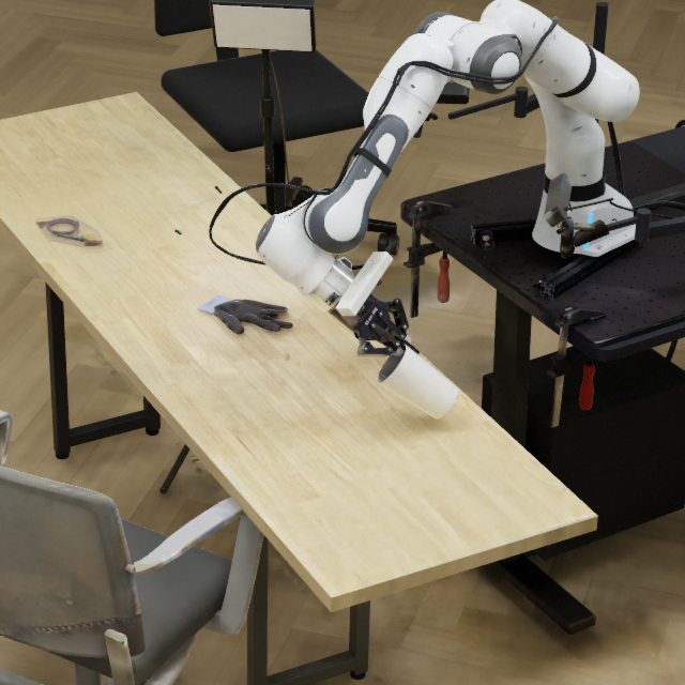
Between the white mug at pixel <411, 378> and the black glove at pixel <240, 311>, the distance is 0.5 m.
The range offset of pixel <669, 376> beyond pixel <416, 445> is 0.8 m.
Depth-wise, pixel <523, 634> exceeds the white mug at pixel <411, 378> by 0.7 m.
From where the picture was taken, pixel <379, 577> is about 3.7 m away.
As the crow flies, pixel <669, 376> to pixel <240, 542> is 1.2 m.
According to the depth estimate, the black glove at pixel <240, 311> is 4.4 m from the camera.
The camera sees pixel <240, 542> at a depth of 4.0 m.
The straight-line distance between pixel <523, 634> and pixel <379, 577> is 1.1 m.
